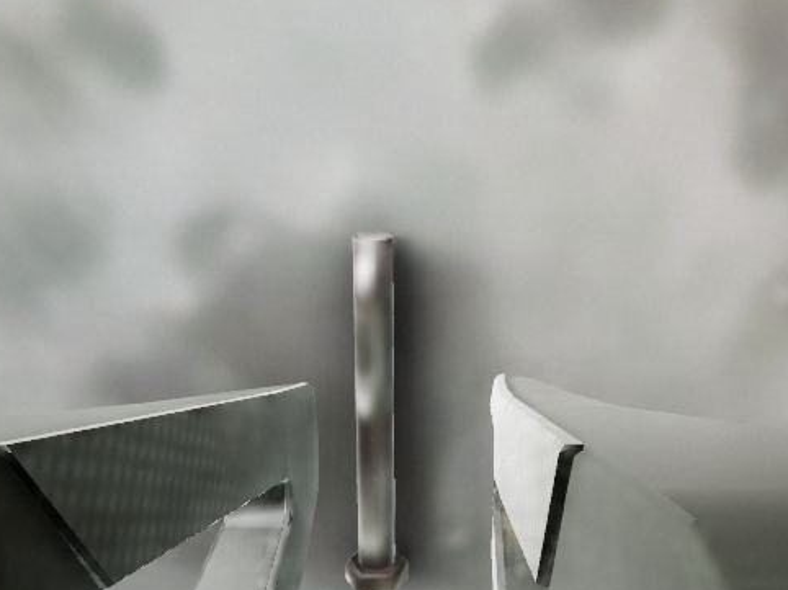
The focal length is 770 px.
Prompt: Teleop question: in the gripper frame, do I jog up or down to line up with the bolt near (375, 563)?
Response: Down.

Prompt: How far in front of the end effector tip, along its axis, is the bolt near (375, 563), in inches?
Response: 0.3 in.

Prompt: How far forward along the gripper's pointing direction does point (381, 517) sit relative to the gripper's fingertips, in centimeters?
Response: 0.8 cm.

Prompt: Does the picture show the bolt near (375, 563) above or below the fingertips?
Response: Below.

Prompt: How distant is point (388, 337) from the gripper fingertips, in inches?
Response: 0.5 in.

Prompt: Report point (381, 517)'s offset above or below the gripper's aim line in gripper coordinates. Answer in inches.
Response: Down: 0.7 in.

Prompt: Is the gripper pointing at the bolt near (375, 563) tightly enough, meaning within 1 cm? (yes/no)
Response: No.

